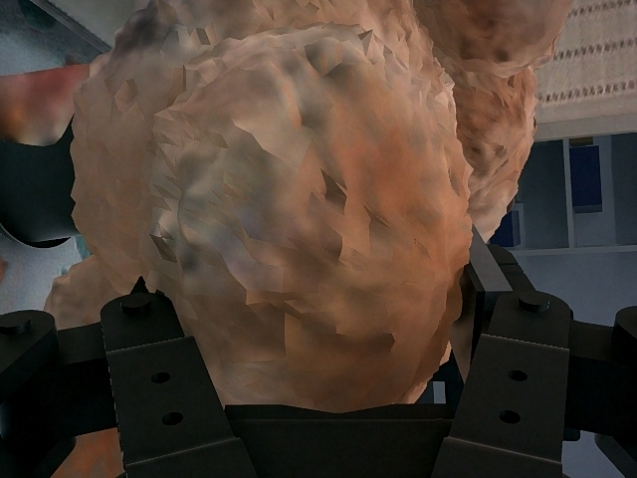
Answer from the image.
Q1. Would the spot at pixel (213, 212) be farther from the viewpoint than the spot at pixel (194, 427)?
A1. yes

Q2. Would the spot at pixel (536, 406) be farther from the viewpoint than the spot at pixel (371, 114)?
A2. no

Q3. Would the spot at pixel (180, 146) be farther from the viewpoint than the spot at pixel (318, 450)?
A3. yes

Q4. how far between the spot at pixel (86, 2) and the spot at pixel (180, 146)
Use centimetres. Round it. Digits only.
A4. 35

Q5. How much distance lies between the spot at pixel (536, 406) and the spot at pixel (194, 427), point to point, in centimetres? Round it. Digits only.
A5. 4

